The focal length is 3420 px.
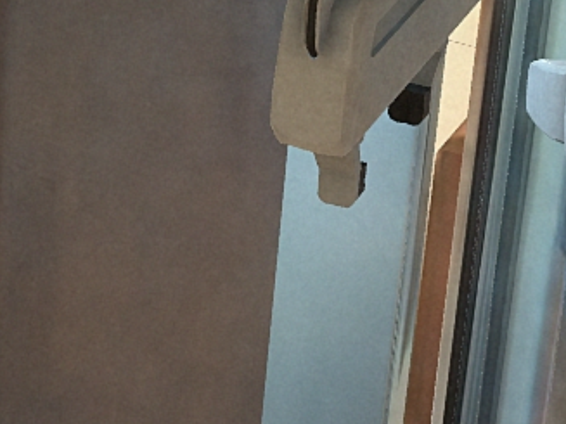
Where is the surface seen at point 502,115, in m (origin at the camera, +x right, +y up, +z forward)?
(0.155, 0.068, 2.418)

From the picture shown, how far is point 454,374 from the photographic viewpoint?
253.2 cm

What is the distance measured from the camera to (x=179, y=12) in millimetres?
1711

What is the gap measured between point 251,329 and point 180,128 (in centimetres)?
22.5

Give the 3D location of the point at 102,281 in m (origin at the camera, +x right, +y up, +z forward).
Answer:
(-0.090, -0.035, 1.710)

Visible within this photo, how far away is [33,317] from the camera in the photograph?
1636mm

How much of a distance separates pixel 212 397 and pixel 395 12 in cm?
45.1

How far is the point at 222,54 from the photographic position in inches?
70.27

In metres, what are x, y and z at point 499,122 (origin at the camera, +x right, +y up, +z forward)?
(0.153, 0.064, 2.421)

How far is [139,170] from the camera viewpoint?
1717mm

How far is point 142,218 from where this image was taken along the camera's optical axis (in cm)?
174.0

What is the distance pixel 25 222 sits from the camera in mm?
1595

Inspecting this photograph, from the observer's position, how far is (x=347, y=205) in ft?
5.087

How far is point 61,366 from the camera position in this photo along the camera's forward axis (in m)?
1.688
